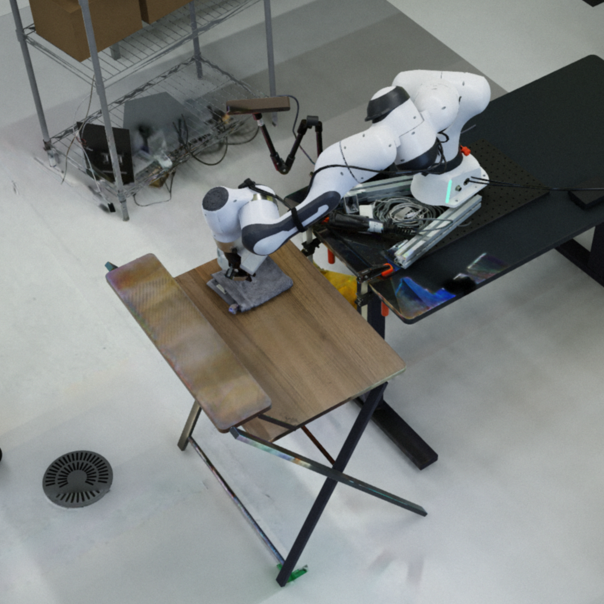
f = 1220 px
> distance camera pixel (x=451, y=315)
roughly 14 feet
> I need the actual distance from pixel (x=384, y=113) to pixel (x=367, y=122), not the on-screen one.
roughly 7 feet
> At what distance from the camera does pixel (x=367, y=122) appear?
roughly 16 feet
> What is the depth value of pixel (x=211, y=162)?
roughly 16 feet
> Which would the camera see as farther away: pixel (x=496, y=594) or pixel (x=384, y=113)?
pixel (x=496, y=594)
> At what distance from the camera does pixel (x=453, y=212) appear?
roughly 11 feet
